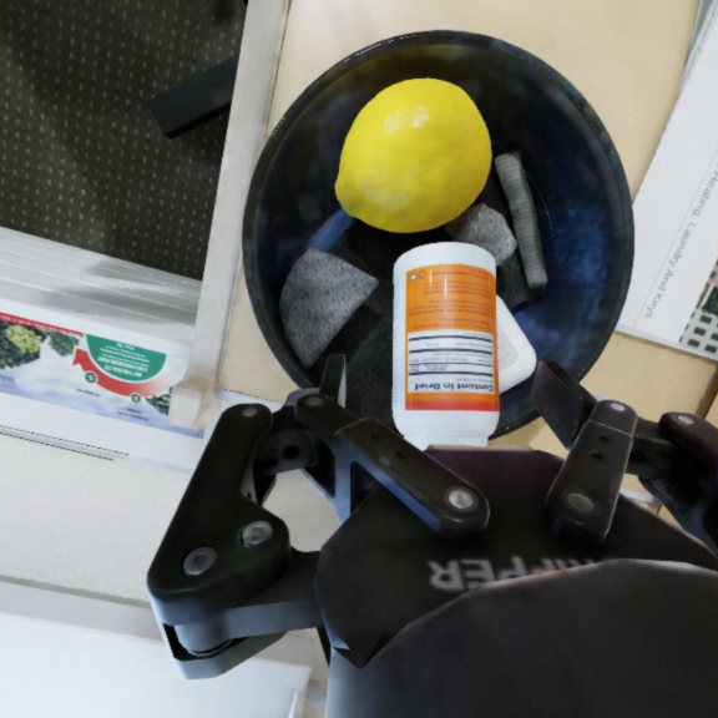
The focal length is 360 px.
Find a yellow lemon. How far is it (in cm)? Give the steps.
Position in the image: (414, 176)
Opposite edges: (347, 135), (487, 177)
Span in pixels = √((487 − 347)² + (177 − 135)²) = 146 px
Actual span ≈ 6.5 cm
Depth = focal length × actual span / span in pixels = 360 × 6.5 / 146 = 16.0 cm
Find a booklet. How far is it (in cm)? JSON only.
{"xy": [701, 18], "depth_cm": 20.4}
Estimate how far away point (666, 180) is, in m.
0.221
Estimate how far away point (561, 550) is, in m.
0.071
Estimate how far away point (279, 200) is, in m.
0.180
